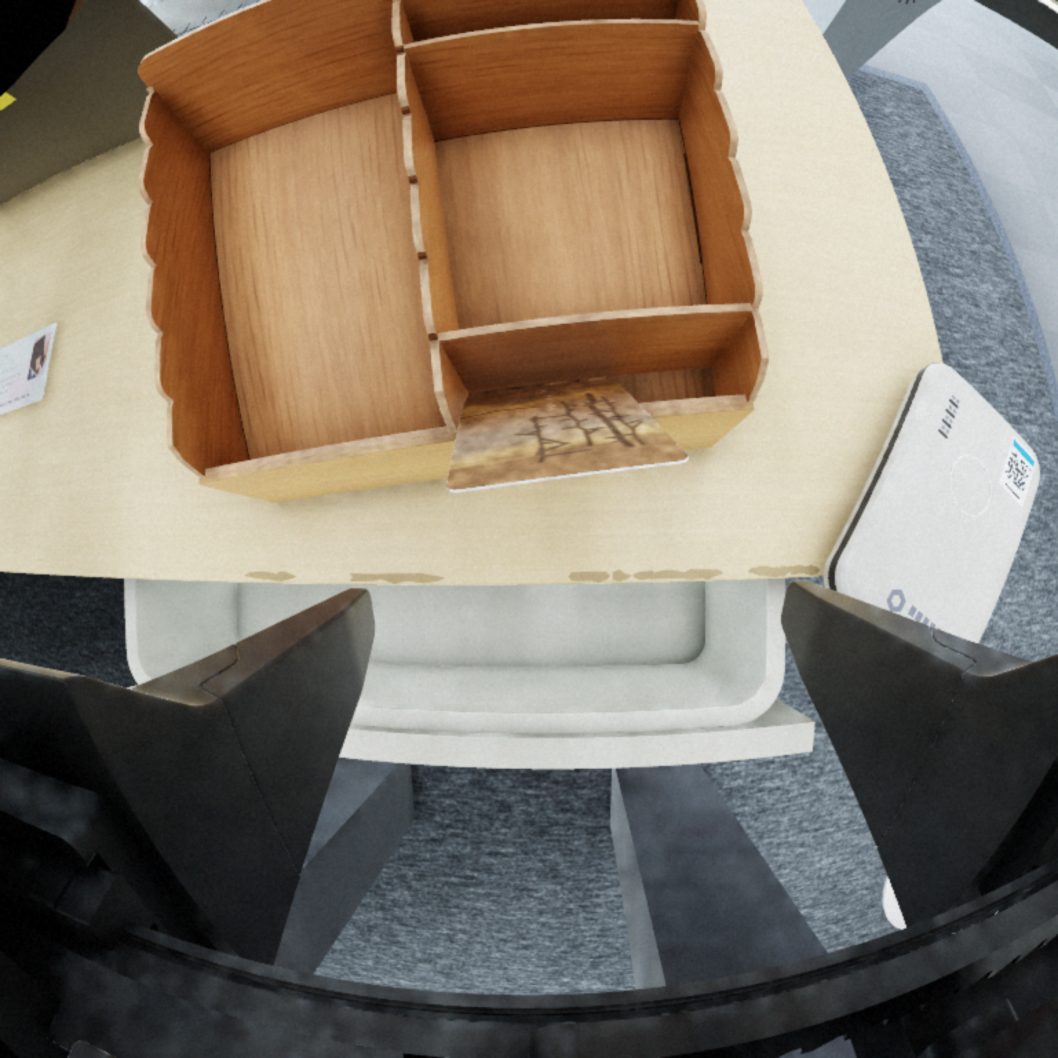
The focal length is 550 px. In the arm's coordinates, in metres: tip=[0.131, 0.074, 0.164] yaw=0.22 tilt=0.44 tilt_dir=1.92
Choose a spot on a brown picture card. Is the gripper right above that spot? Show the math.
Brown picture card: at (550, 436)
Where the gripper would land: (572, 583)
Gap right in the image ~ -0.008 m
Gap up in the image ~ 0.043 m
Image right, in the arm's axes = (cos(yaw), sin(yaw)) = (cos(0.22), sin(0.22)) = (0.976, 0.218)
Image up, in the arm's axes = (-sin(yaw), cos(yaw)) = (-0.218, 0.976)
Move = gap right * image right + gap up * image up = -0.008 * (0.976, 0.218) + 0.043 * (-0.218, 0.976) = (-0.017, 0.040) m
Goal = tip + move = (0.131, 0.074) + (-0.017, 0.040) = (0.114, 0.114) m
Length of the move = sqrt((-0.017)**2 + 0.040**2) = 0.043 m
Lined up (within 0.02 m)? 0.043 >= 0.02, so no
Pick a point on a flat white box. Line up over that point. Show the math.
Flat white box: at (941, 456)
Where the gripper would land: (572, 583)
Gap right in the image ~ 0.160 m
Gap up in the image ~ 0.051 m
Image right, in the arm's axes = (cos(yaw), sin(yaw)) = (cos(0.22), sin(0.22)) = (0.976, 0.218)
Image up, in the arm's axes = (-sin(yaw), cos(yaw)) = (-0.218, 0.976)
Move = gap right * image right + gap up * image up = 0.160 * (0.976, 0.218) + 0.051 * (-0.218, 0.976) = (0.145, 0.085) m
Goal = tip + move = (0.131, 0.074) + (0.145, 0.085) = (0.276, 0.159) m
Length of the move = sqrt(0.145**2 + 0.085**2) = 0.168 m
Lined up before the move (within 0.02 m)? 0.168 >= 0.02, so no
